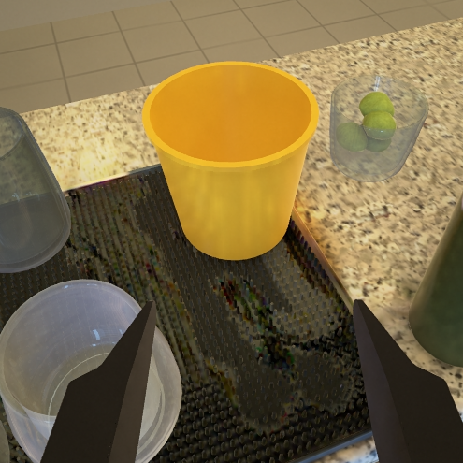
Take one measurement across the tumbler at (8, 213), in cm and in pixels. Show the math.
Actual size ≈ 12.3 cm
Opposite edges: (8, 108), (8, 273)
Apparent size = 273 - 108 = 165 px
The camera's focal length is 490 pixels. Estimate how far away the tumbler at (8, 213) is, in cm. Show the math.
Distance from the camera = focal length · actual size / apparent size = 490 · 12.3 / 165 = 36.5 cm
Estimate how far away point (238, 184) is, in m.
0.317
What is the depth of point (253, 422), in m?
0.322
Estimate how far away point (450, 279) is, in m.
0.298
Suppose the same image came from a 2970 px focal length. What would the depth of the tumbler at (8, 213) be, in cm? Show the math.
Distance from the camera = focal length · actual size / apparent size = 2970 · 12.3 / 165 = 221.4 cm
